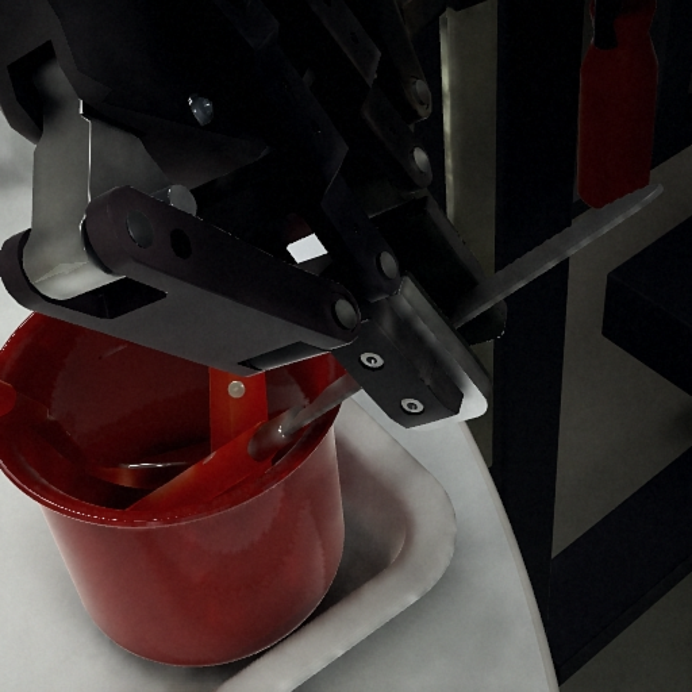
Q1. How far is the knife at pixel 243,456 from where the picture was taken? (in inches)
A1. About 11 inches

Q2. Identify whichever of the spot at pixel 18,534 and the spot at pixel 96,558 lies farther from the camera.
A2. The spot at pixel 18,534

Q3. the camera and the spot at pixel 633,504 more than 20 inches apart?
A3. Yes

Q4. quick check: the spot at pixel 291,668 or the spot at pixel 23,568 closer to cam?
A4. The spot at pixel 291,668

Q5. depth of the spot at pixel 666,99
(in inches)
A5. About 62 inches

Q6. What is the depth value of the spot at pixel 61,473? (in inches)
A6. About 13 inches

